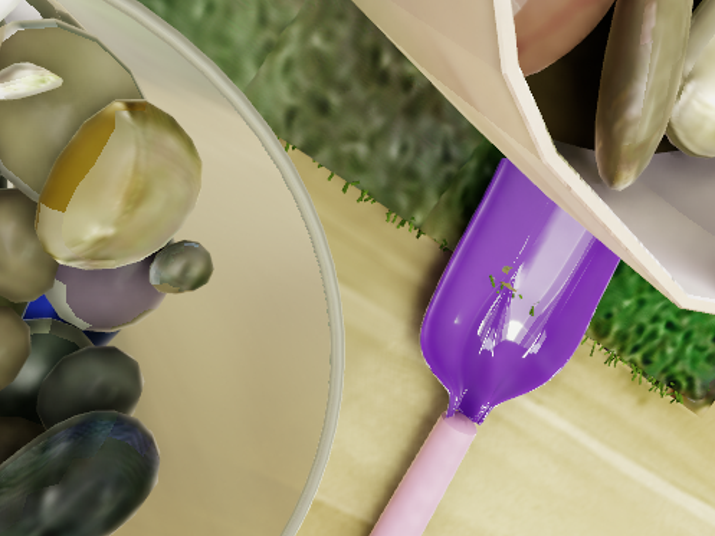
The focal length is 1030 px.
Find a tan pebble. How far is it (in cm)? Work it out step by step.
Position in the image: (102, 217)
Endpoints: (65, 264), (174, 119)
Span in pixels = √((174 - 65)² + (264 - 119)²) = 181 px
True span ≈ 4.2 cm
Depth = focal length · true span / span in pixels = 1030 · 4.2 / 181 = 23.9 cm
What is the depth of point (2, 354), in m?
0.256
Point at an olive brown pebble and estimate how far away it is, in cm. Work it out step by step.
Position in the image: (642, 59)
Endpoints: (608, 38), (685, 53)
Span in pixels = √((685 - 608)² + (53 - 38)²) = 78 px
True span ≈ 1.8 cm
Depth = focal length · true span / span in pixels = 1030 · 1.8 / 78 = 23.8 cm
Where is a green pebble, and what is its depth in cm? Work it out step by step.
Position in the image: (170, 266)
Endpoints: (149, 267), (213, 267)
Span in pixels = 213 - 149 = 64 px
True span ≈ 1.6 cm
Depth = focal length · true span / span in pixels = 1030 · 1.6 / 64 = 25.8 cm
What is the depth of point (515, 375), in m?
0.411
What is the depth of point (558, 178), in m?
0.173
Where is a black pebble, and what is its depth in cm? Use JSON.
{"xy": [33, 499], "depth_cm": 23.8}
